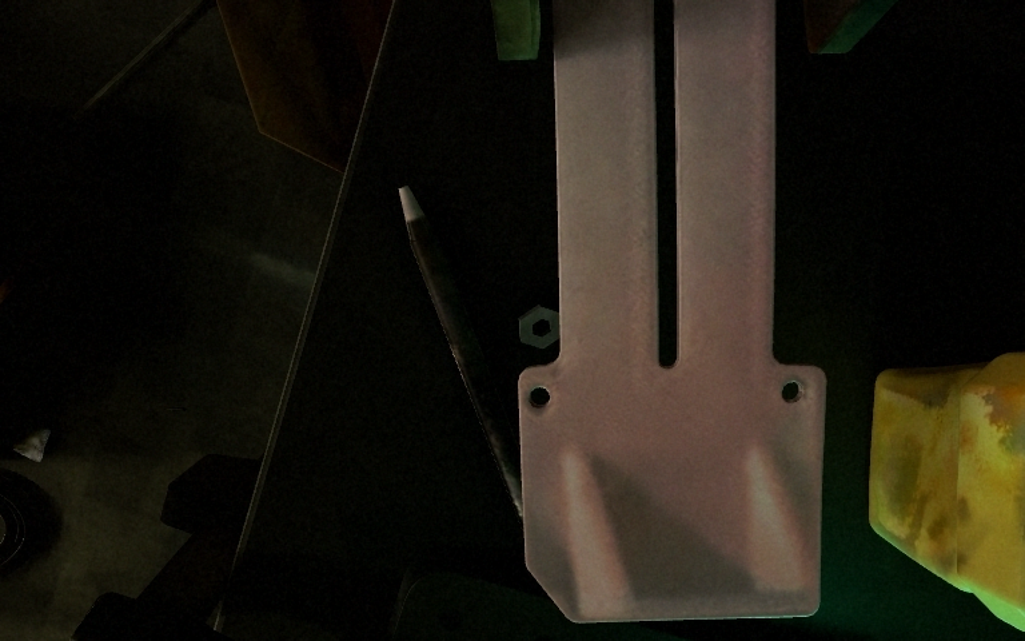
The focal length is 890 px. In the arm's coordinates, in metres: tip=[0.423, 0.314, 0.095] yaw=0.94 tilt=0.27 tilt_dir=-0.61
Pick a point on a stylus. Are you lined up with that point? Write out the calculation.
Stylus: pixel (501, 444)
Going straight down, the gripper lands at: (620, 56)
Error right in the image: about -0.033 m
Error up in the image: about -0.095 m
Image right, in the arm's axes = (cos(yaw), sin(yaw)) = (cos(0.94), sin(0.94)) = (0.590, 0.808)
Image up, in the arm's axes = (-sin(yaw), cos(yaw)) = (-0.808, 0.590)
Move = error right * image right + error up * image up = -0.033 * (0.590, 0.808) + (-0.095) * (-0.808, 0.590) = (0.057, -0.083) m
Goal = tip + move = (0.423, 0.314) + (0.057, -0.083) = (0.480, 0.231) m
Distance to move = sqrt(0.057^2 + (-0.083)^2) = 0.101 m
Lined up (within 0.02 m)? 0.101 >= 0.02, so no
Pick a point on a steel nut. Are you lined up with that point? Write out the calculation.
Steel nut: pixel (537, 338)
Going straight down, the gripper lands at: (620, 56)
Error right in the image: about -0.023 m
Error up in the image: about -0.068 m
Image right, in the arm's axes = (cos(yaw), sin(yaw)) = (cos(0.94), sin(0.94)) = (0.590, 0.808)
Image up, in the arm's axes = (-sin(yaw), cos(yaw)) = (-0.808, 0.590)
Move = error right * image right + error up * image up = -0.023 * (0.590, 0.808) + (-0.068) * (-0.808, 0.590) = (0.041, -0.059) m
Goal = tip + move = (0.423, 0.314) + (0.041, -0.059) = (0.464, 0.255) m
Distance to move = sqrt(0.041^2 + (-0.059)^2) = 0.072 m
Lined up (within 0.02 m)? 0.072 >= 0.02, so no
